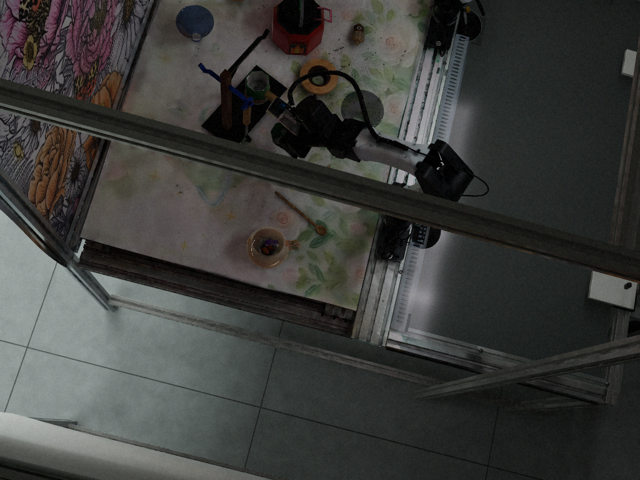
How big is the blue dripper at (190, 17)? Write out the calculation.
Real size ≈ 9.7 cm
Edges: (181, 8), (208, 34)
Size in pixels = √((208 − 181)² + (34 − 8)²) = 37 px
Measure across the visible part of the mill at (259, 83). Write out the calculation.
Real size ≈ 8.7 cm
Edges: (258, 70), (262, 103)
Size in pixels = √((262 − 258)² + (103 − 70)²) = 33 px
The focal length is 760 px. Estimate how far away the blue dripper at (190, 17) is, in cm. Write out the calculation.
Distance = focal length × real size / size in pixels = 760 × 9.7 / 37 = 199.2 cm
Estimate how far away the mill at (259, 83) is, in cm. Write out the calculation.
Distance = focal length × real size / size in pixels = 760 × 8.7 / 33 = 200.4 cm
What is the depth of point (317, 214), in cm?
194.4
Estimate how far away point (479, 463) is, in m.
2.603
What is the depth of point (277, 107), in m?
1.742
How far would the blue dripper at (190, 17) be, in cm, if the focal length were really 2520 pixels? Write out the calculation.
Distance = focal length × real size / size in pixels = 2520 × 9.7 / 37 = 660.6 cm
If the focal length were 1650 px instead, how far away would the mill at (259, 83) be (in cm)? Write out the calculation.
Distance = focal length × real size / size in pixels = 1650 × 8.7 / 33 = 435.0 cm
